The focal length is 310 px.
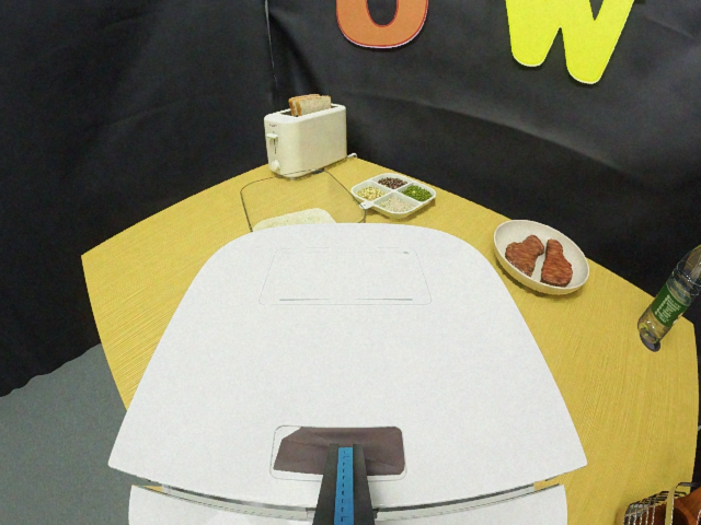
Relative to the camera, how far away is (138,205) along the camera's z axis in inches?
40.42

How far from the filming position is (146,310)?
44.8 centimetres

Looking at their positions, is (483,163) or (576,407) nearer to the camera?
(576,407)

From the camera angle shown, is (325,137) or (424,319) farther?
(325,137)

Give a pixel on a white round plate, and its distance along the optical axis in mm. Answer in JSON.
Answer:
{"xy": [519, 231], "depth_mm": 600}

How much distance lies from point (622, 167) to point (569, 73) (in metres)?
0.244

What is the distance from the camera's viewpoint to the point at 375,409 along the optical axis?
0.132 m

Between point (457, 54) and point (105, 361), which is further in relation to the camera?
point (105, 361)

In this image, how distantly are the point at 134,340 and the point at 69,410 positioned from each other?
118.4cm

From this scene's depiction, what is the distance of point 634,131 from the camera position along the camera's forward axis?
1.421 feet

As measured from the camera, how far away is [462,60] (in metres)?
0.650

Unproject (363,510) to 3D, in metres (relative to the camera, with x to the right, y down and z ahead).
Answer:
(0.004, 0.069, 0.068)

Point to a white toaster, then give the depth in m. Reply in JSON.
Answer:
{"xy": [315, 144], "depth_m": 0.768}

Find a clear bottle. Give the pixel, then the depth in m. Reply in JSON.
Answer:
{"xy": [684, 284], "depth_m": 0.291}

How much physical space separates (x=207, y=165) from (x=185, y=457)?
118.6 centimetres

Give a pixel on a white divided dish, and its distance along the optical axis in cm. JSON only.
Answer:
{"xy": [418, 203], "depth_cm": 65.7}

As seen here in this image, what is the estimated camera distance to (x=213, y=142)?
103.9cm

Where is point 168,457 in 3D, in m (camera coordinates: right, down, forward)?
(-0.083, 0.089, 0.106)

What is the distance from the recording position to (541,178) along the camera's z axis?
0.664 meters

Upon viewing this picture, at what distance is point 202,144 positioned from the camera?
103.0cm

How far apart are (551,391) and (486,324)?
59 mm
